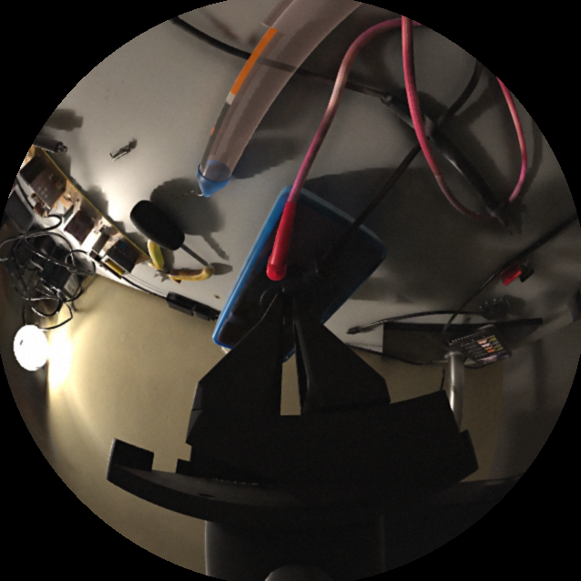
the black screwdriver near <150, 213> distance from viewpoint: 12.1 cm
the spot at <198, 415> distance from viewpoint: 3.9 cm
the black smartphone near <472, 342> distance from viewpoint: 18.9 cm
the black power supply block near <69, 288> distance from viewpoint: 27.6 cm
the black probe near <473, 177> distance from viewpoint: 5.8 cm
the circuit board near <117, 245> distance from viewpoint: 18.0 cm
